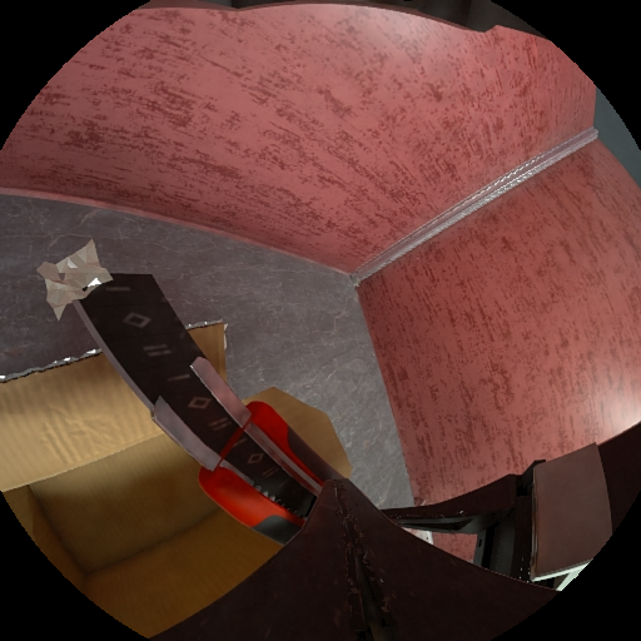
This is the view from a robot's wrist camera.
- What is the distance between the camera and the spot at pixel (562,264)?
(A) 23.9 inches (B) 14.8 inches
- (B) 14.8 inches
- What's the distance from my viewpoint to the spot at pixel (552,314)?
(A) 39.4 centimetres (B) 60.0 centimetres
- (A) 39.4 centimetres
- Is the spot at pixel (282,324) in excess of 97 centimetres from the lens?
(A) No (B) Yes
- (A) No
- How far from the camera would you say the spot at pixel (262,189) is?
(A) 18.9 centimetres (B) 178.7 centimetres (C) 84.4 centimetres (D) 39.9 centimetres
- (D) 39.9 centimetres
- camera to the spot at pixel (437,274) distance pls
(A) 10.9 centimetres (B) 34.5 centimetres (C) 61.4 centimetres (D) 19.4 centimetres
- (C) 61.4 centimetres
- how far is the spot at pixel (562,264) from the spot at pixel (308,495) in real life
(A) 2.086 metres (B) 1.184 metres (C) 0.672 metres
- (C) 0.672 metres
